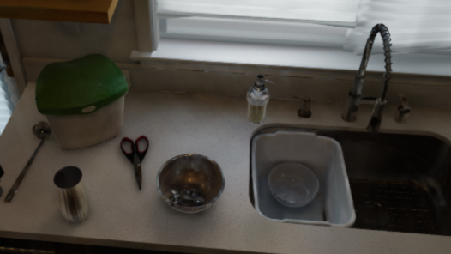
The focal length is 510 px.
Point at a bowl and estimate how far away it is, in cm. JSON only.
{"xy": [289, 182], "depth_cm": 180.6}
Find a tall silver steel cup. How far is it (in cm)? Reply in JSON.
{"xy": [78, 193], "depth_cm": 137.3}
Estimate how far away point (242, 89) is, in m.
1.83
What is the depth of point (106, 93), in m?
1.53
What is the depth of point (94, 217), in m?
1.45
